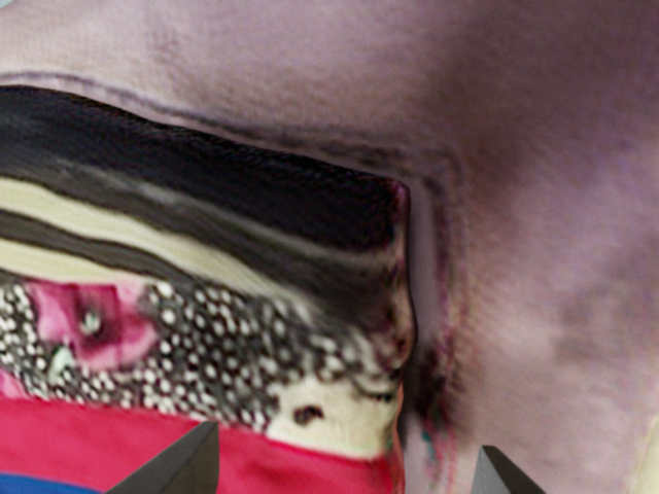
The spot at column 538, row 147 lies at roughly 4.3 inches from the camera.
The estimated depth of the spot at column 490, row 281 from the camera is 4.9 inches.
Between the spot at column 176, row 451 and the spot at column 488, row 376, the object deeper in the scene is the spot at column 488, row 376.
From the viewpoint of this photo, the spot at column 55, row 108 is 6.3 inches away.
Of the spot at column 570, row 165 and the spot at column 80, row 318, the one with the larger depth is the spot at column 80, row 318.
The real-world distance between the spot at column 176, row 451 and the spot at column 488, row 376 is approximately 2.8 inches.
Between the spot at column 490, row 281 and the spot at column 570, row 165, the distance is 1.2 inches.
